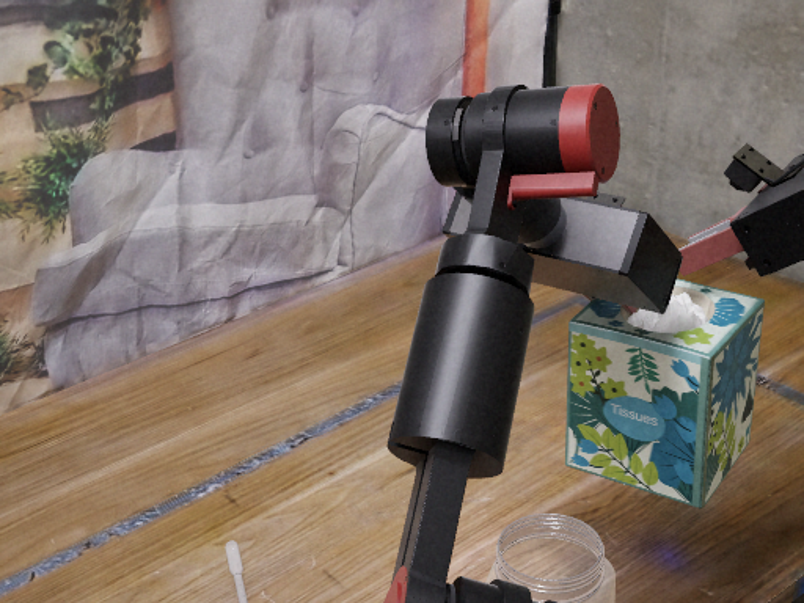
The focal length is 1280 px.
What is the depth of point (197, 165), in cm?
148.4
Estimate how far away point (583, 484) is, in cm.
124.7
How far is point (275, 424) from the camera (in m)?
1.36
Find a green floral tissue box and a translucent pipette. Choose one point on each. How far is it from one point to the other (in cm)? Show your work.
Green floral tissue box: at (650, 399), depth: about 93.9 cm
Translucent pipette: at (237, 573), depth: about 113.7 cm
Difference across the image: about 36.9 cm
Depth difference = 113.7 - 93.9 = 19.8 cm
Distance = sqrt(difference across the image^2 + depth difference^2) = sqrt(36.9^2 + 19.8^2) = 41.9 cm
